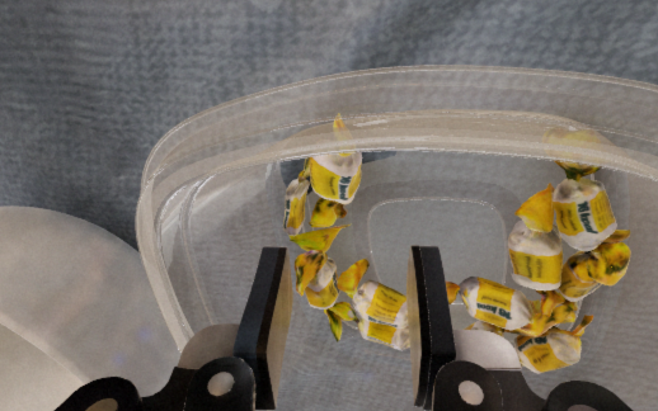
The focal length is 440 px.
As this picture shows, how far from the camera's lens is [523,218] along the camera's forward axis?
13.8 cm

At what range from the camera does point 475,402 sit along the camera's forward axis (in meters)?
0.07

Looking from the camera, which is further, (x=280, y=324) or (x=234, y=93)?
(x=234, y=93)

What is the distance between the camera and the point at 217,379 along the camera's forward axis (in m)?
0.08

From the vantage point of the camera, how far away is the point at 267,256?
114 millimetres

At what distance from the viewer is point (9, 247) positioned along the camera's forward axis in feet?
0.57

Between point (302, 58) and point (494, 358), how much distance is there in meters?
0.11

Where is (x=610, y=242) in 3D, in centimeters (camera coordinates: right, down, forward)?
(9.3, 1.2, 14.1)

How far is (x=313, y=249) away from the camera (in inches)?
7.23

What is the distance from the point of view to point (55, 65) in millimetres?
187

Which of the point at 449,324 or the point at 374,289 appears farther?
the point at 374,289

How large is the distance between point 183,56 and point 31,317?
10.5cm

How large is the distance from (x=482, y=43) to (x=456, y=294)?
0.10m

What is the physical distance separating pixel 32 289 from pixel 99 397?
4.21 inches

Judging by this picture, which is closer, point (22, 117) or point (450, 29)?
point (450, 29)

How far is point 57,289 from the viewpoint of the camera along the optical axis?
17.0cm

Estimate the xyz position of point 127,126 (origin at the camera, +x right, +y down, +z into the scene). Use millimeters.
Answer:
(-83, -33, 191)
